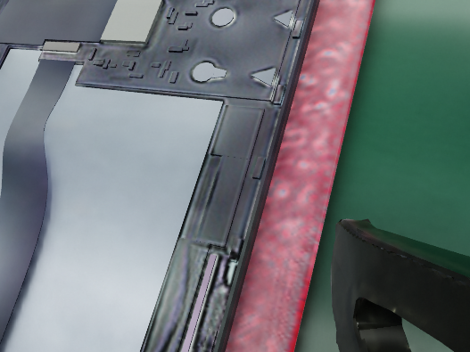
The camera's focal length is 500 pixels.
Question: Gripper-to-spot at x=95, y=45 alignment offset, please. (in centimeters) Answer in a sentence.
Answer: Move 2.1 cm left and 1.6 cm up to align with the spot at x=95, y=45.

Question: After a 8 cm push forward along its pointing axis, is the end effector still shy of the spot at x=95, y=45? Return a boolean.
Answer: True

